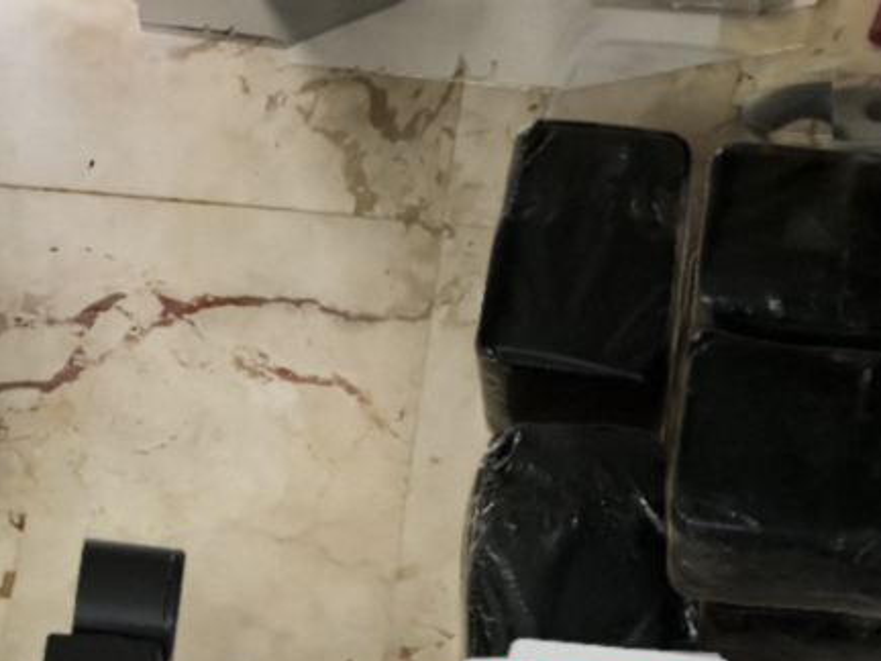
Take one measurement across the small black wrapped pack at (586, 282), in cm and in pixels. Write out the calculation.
True size ≈ 25.3 cm
Opposite edges: (487, 270), (680, 294)
Apparent size = √((680 - 487)² + (294 - 270)²) = 194 px
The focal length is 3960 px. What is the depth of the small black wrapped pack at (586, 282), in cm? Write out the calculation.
Depth = focal length × true size / apparent size = 3960 × 25.3 / 194 = 516.4 cm
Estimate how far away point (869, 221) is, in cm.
465.5
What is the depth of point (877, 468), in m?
4.488
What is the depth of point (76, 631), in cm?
397.6
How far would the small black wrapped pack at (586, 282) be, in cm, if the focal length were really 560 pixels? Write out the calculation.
Depth = focal length × true size / apparent size = 560 × 25.3 / 194 = 73.0 cm
